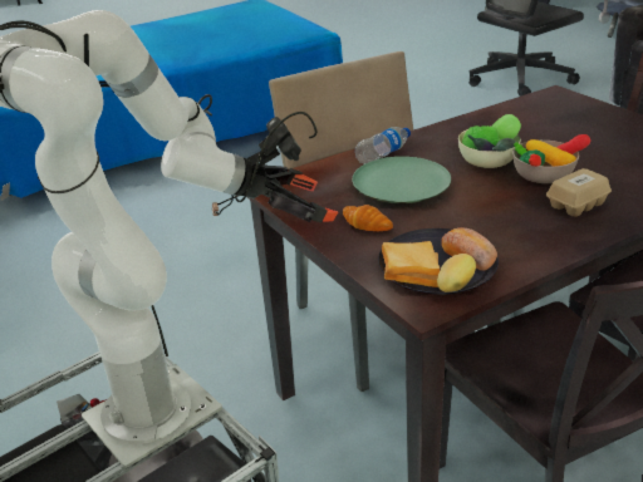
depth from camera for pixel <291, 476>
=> 7.1 feet
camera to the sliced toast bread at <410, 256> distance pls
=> 5.4 feet
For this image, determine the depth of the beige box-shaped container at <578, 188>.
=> 6.0 feet
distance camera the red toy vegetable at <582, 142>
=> 6.5 feet
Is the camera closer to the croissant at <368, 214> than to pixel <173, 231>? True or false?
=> true
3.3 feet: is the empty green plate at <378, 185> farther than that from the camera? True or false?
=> true
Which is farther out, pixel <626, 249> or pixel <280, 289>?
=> pixel <280, 289>
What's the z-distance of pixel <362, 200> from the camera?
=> 6.5 feet
